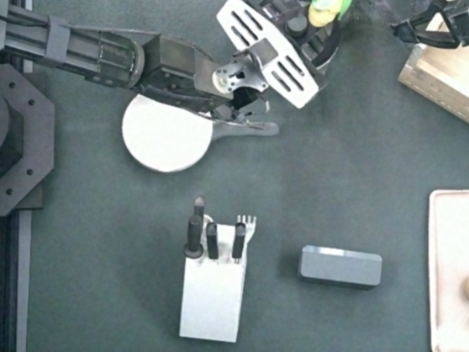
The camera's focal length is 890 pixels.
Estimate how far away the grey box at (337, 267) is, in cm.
109.4
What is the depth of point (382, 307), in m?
1.138
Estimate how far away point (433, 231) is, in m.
1.157
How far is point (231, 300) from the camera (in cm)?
104.4
